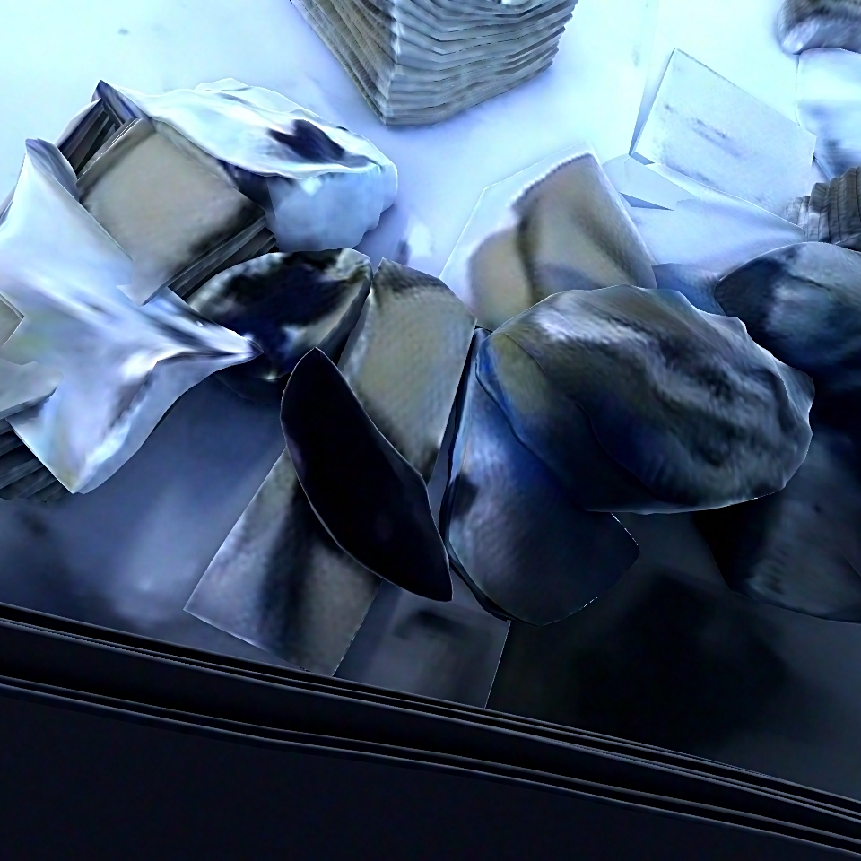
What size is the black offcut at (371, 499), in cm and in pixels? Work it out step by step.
Real size: about 13.1 cm
Endpoints: (285, 389), (450, 601)
Size in the image = sqrt((450 - 285)^2 + (601 - 389)^2) = 269 px
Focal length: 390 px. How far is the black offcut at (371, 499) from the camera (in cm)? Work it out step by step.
Distance = focal length * real size / size in the image = 390 * 13.1 / 269 = 19.0 cm
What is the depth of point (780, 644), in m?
0.319
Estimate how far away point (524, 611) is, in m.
0.237
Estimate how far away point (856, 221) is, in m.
0.334
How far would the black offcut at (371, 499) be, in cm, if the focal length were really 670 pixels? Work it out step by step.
Distance = focal length * real size / size in the image = 670 * 13.1 / 269 = 32.6 cm
